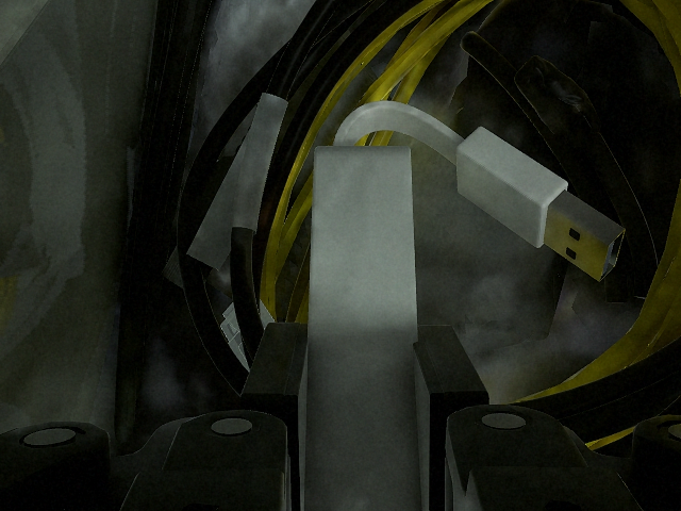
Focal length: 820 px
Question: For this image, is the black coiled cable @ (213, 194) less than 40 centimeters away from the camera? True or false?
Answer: true

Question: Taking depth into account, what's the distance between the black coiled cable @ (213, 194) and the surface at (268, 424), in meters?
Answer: 0.126 meters

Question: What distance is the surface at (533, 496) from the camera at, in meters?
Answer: 0.063 meters

